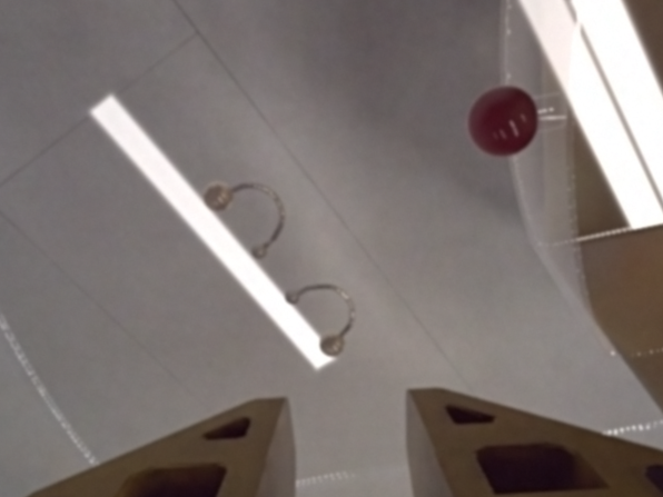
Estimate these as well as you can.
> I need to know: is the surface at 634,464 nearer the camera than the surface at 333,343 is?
Yes.
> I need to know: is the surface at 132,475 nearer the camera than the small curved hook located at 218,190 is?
Yes.
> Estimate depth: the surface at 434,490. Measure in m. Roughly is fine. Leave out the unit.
0.07
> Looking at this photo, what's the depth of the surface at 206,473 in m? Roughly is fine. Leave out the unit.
0.07
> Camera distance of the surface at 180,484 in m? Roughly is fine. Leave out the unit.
0.07
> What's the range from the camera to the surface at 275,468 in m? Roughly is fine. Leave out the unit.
0.08
